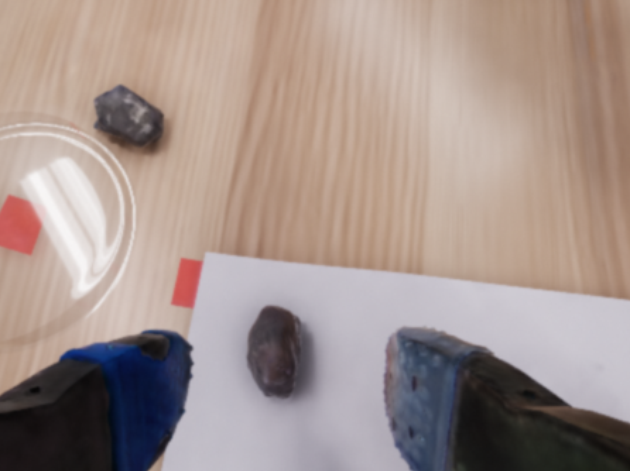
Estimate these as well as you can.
Query: What distance along the pointing axis separates the jaws from the dark grey mineral located at 147,121? Tell me briefly.
Result: 10.0 centimeters ahead.
Query: I need the distance from the fingertips to the dark mineral located at 269,332. Tell me briefly.
Result: Close to 4.0 centimeters.
Query: lateral offset of the dark grey mineral located at 147,121 from the end effector's fingertips. Tell me briefly.
Result: Approximately 5.8 centimeters left.
Query: How far apart sideways are the gripper tips and the point at 109,31, and in what direction? Tell me briefly.
Result: Close to 8.5 centimeters left.
Query: Tell me the distance from the viewpoint to the point at 109,31. Answer in a sentence.
Result: I'd say 22.0 centimeters.
Query: How far off is the point at 547,145 from the hand's fingertips? Tell me briefly.
Result: 15.4 centimeters in a straight line.
Query: If the gripper moves 20 centimeters in the direction it points, is it still short of the point at 448,76, or not?
Result: no
